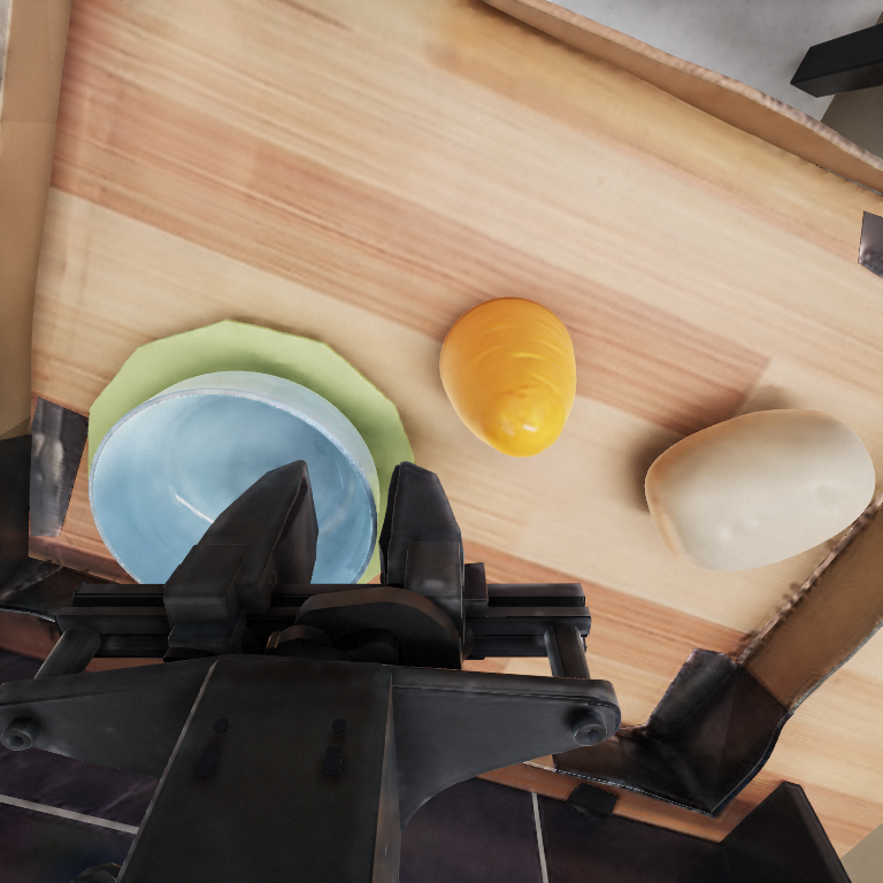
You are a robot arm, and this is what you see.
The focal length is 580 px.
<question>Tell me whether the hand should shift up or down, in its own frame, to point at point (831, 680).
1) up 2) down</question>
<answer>2</answer>
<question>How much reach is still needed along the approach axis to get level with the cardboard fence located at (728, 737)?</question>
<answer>1.1 centimetres</answer>
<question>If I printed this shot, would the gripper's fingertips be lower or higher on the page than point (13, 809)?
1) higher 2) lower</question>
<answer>1</answer>
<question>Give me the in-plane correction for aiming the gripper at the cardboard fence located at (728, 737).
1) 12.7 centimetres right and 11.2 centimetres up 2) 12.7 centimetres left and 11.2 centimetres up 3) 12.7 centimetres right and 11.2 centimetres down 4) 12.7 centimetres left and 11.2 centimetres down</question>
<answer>3</answer>
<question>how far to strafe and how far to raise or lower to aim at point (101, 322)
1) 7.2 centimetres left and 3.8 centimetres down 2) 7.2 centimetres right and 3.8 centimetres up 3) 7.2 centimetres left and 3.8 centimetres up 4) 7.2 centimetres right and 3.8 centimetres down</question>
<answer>3</answer>
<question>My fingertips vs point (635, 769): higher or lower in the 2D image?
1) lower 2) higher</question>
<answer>2</answer>
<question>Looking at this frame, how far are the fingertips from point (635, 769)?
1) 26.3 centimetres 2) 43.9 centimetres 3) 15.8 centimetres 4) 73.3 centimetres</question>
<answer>3</answer>
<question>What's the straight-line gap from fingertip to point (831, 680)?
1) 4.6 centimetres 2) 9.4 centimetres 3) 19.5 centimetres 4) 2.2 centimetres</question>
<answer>3</answer>
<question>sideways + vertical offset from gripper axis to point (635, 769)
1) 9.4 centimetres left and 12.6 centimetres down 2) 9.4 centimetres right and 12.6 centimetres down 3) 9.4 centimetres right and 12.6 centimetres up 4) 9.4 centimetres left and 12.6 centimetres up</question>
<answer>2</answer>
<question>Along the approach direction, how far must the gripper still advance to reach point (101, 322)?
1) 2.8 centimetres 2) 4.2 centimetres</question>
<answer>1</answer>
